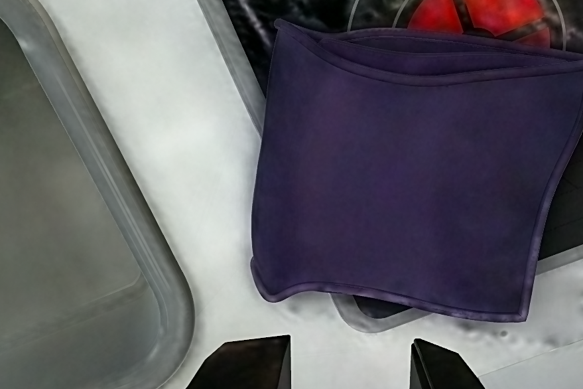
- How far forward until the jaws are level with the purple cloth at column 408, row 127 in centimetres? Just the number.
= 9.0
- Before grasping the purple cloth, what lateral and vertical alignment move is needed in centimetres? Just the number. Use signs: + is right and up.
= [+2.4, +3.7]
